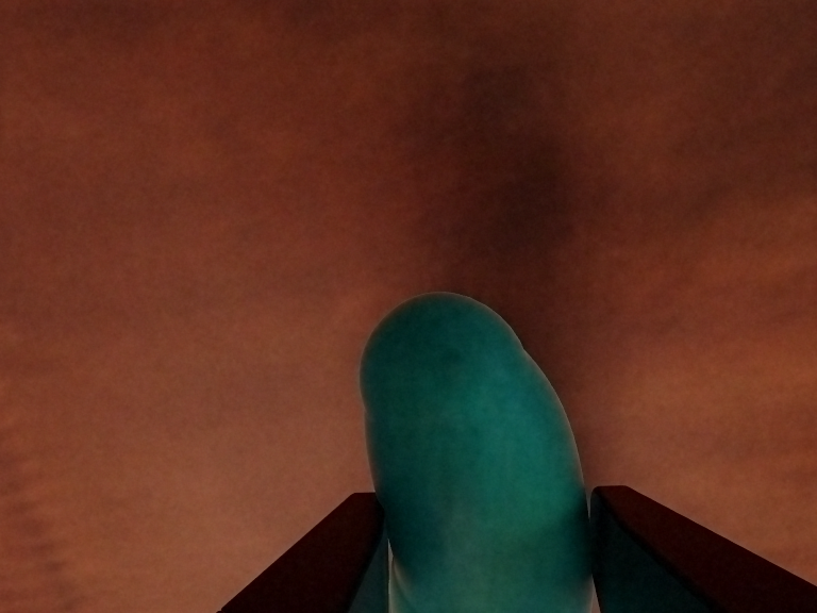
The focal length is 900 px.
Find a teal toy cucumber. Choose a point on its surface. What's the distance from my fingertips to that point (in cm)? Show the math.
Where the fingertips would meet: at (475, 531), depth ~ 11.0 cm
Teal toy cucumber: at (462, 501), depth ~ 9.3 cm
Ahead = object depth - fingertip depth = 9.3 - 11.0 = -1.7 cm
Right of the fingertips ~ -0.3 cm
Down from the fingertips ~ -0.7 cm
Total distance = sqrt(ahead**2 + right**2 + down**2) = sqrt((-1.7)**2 + (-0.3)**2 + (-0.7)**2) = 1.9 cm
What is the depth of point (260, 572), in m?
0.155
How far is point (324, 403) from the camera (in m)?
0.138
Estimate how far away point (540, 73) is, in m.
0.111
